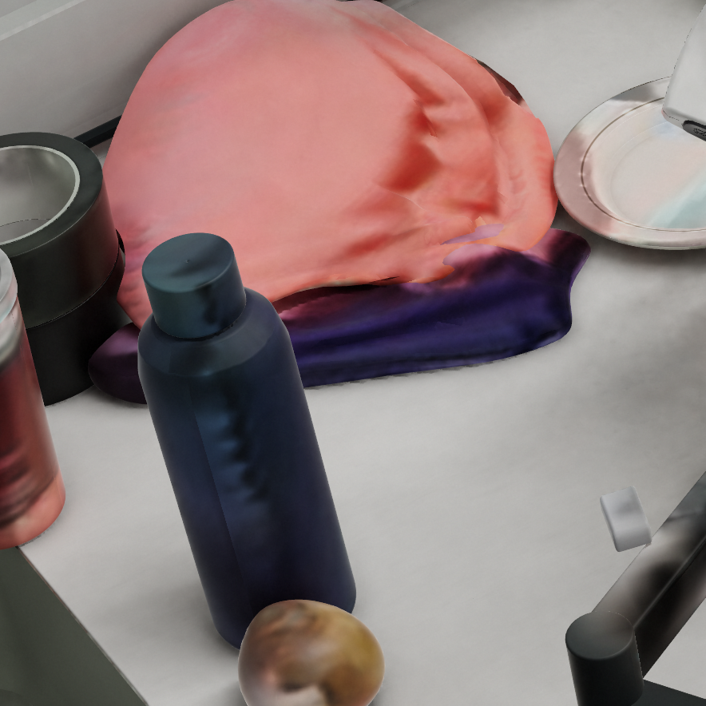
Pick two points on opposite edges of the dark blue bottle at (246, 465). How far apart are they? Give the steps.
True size ~ 7.2 cm
Edge pixels: (172, 488), (318, 444)
Size in the image = sqrt((318 - 172)**2 + (488 - 444)**2) = 152 px
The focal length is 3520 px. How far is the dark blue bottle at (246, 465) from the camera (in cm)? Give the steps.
Depth = focal length * true size / size in the image = 3520 * 7.2 / 152 = 166.7 cm
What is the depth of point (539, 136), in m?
1.978
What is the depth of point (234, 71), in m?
1.976
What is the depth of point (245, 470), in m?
1.633
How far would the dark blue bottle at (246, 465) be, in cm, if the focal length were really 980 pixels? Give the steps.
Depth = focal length * true size / size in the image = 980 * 7.2 / 152 = 46.4 cm
